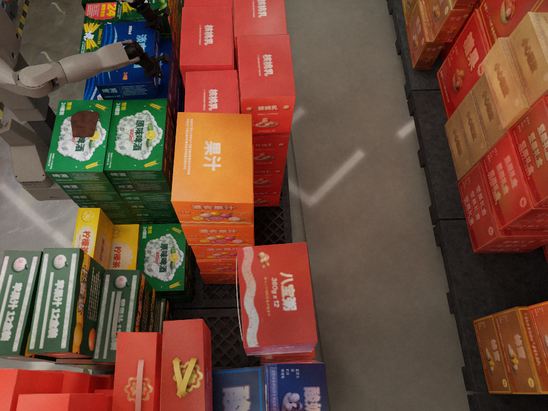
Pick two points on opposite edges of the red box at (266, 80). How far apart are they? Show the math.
True size ≈ 45.7 cm
Opposite edges: (264, 35), (269, 133)
Size in the image = √((269 - 264)² + (133 - 35)²) = 98 px
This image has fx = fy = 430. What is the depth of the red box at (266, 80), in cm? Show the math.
Depth = focal length × true size / size in the image = 430 × 45.7 / 98 = 200.5 cm
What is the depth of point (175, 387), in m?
1.46
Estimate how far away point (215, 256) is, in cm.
221.9
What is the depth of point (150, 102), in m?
2.13
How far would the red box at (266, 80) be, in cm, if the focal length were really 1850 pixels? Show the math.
Depth = focal length × true size / size in the image = 1850 × 45.7 / 98 = 862.7 cm
